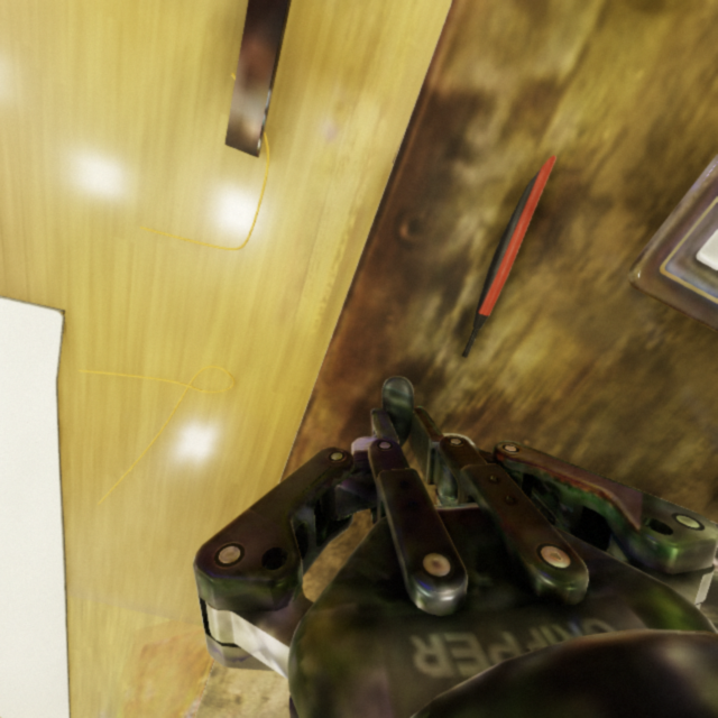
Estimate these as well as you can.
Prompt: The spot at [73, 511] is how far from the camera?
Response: Somewhere near 52.1 in.

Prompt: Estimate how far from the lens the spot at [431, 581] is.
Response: Approximately 2.5 in.

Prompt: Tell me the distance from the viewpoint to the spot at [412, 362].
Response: Close to 6.8 in.

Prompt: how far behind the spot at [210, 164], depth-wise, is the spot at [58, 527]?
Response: Approximately 21.9 in.

